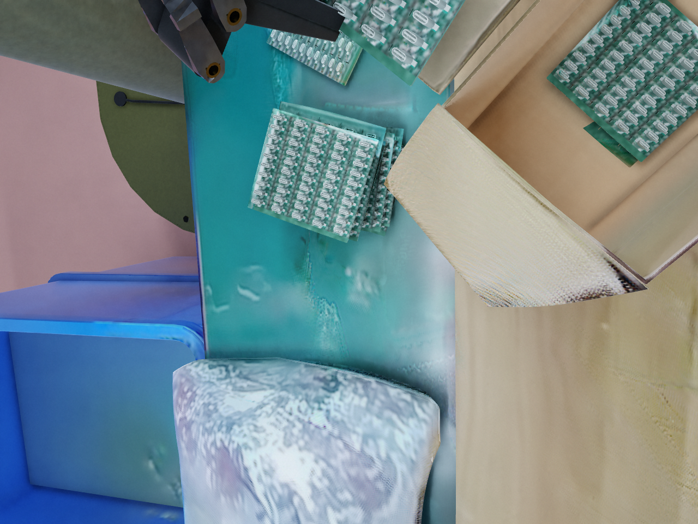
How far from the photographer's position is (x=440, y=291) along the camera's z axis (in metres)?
0.442

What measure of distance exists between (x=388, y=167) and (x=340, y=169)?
0.168 ft

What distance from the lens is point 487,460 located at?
0.427m

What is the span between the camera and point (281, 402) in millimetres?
447

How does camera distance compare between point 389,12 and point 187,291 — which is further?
point 187,291

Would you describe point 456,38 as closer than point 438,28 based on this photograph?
No

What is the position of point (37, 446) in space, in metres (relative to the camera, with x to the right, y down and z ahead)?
(-0.604, 0.359, 0.975)

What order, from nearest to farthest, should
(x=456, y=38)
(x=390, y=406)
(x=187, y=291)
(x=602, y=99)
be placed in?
(x=456, y=38), (x=602, y=99), (x=390, y=406), (x=187, y=291)

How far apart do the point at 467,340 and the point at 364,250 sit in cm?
12.0

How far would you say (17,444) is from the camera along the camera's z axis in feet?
3.202

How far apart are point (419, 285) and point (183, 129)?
68.4 centimetres

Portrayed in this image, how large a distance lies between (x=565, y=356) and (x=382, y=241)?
17.7 centimetres

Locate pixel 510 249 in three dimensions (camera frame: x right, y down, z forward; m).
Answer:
(0.081, -0.006, 0.250)

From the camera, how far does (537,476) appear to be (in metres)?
0.417

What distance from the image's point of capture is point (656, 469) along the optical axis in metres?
0.390

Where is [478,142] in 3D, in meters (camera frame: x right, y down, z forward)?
(0.060, -0.055, 0.232)

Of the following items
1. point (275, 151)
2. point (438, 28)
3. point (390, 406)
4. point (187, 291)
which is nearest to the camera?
point (438, 28)

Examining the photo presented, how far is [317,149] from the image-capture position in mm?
383

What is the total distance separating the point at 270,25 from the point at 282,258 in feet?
0.998

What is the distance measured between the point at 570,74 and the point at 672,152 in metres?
0.090

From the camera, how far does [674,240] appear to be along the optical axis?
0.752 feet

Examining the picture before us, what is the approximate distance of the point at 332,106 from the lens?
444 mm

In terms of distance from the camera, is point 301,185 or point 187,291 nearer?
point 301,185
